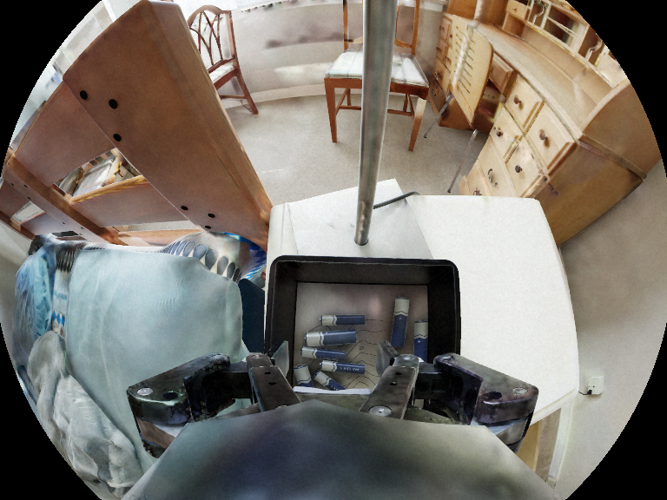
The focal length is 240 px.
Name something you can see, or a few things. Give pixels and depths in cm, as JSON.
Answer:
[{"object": "table lamp", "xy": [402, 236], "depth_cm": 26.7}, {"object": "large battery", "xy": [309, 337], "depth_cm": 21.1}, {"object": "chair", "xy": [416, 84], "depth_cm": 83.1}, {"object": "small battery", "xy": [344, 366], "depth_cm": 20.6}]

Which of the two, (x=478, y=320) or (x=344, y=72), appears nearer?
(x=478, y=320)

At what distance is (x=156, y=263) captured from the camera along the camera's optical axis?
0.777 ft

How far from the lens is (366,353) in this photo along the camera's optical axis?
0.218 metres

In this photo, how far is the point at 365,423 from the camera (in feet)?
0.075

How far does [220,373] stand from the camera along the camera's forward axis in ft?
0.296

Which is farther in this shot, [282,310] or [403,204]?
[403,204]

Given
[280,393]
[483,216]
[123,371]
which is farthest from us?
[483,216]

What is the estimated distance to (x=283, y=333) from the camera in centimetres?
20.4

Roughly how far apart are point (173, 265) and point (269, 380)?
0.234m

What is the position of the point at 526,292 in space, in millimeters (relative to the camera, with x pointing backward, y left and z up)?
(-242, -264, -59)

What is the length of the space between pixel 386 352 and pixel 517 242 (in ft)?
0.956

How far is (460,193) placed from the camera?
3.613ft

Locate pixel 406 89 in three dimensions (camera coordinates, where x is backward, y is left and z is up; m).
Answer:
(-0.869, -0.337, 0.735)

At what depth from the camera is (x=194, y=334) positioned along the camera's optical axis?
0.589ft

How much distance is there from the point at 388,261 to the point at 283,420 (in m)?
0.185

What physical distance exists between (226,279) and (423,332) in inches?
7.58

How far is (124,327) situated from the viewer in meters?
0.185
